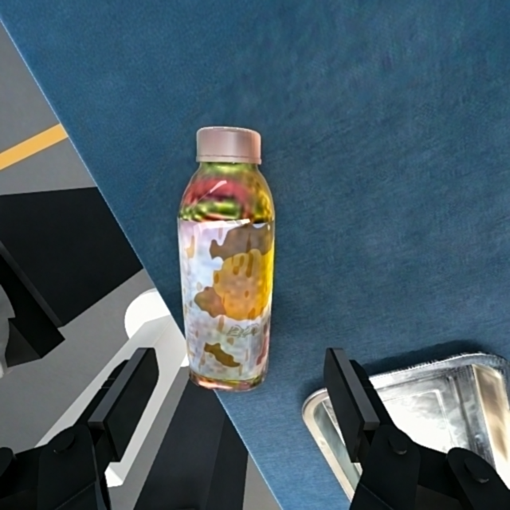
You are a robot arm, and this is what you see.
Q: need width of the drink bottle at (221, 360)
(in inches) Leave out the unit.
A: 2
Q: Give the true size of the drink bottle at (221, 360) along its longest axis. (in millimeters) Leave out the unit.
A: 151
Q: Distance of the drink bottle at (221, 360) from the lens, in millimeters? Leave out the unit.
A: 150
